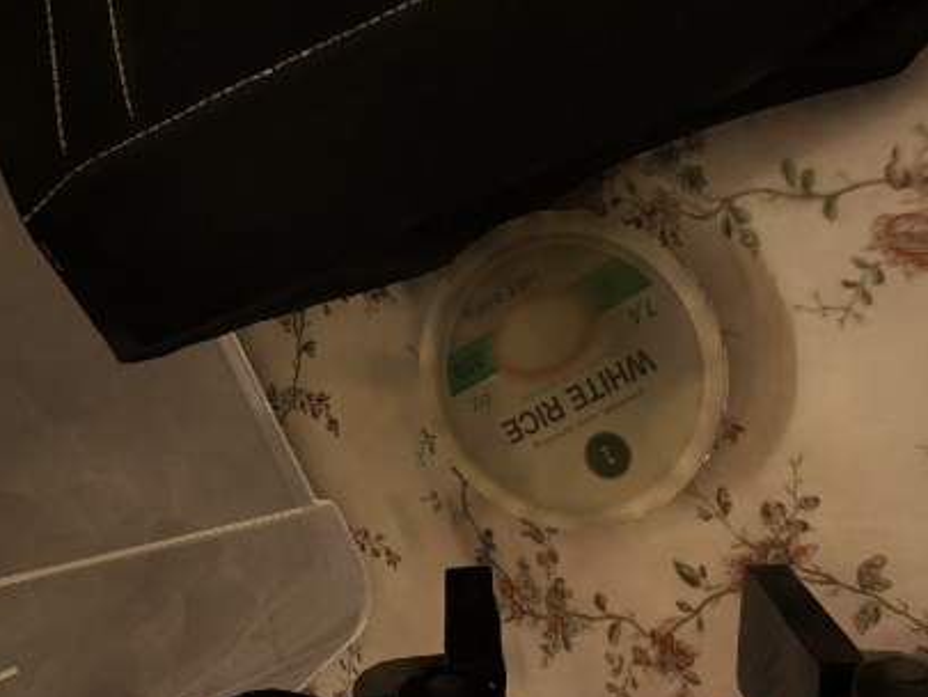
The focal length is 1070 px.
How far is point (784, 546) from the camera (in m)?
0.426
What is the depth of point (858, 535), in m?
0.412
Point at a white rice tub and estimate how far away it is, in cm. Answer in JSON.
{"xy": [583, 361], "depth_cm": 41.2}
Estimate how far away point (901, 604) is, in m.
0.412
